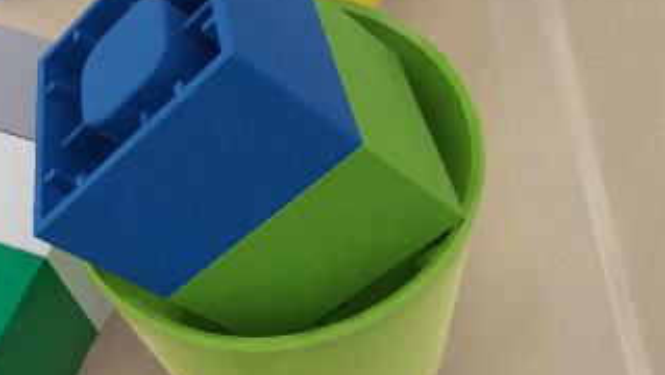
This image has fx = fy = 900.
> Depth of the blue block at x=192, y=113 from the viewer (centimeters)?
8.8
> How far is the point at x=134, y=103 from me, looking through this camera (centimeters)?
9.6
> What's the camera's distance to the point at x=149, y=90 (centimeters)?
9.6
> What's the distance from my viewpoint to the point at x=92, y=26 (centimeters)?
11.4
